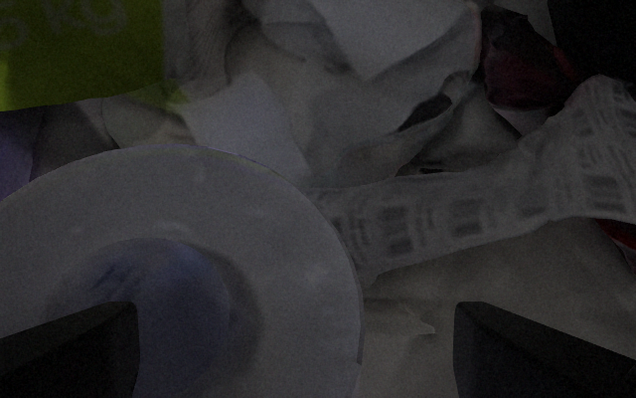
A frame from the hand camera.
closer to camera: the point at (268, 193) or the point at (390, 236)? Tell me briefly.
The point at (268, 193) is the nearer one.
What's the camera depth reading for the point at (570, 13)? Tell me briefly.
37.4 centimeters or so.
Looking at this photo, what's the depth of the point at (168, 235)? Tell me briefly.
Maybe 16.5 centimeters.
